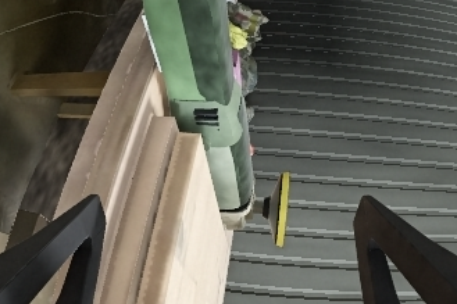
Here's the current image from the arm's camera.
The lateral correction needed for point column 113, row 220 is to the left.
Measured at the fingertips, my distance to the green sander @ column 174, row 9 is 133 millimetres.
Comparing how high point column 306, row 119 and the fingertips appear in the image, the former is higher.
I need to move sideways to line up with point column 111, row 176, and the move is 69 millimetres to the left.
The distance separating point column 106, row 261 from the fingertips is 113 millimetres.
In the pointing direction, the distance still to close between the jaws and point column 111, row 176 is 68 millimetres.
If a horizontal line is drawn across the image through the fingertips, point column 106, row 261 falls below it.
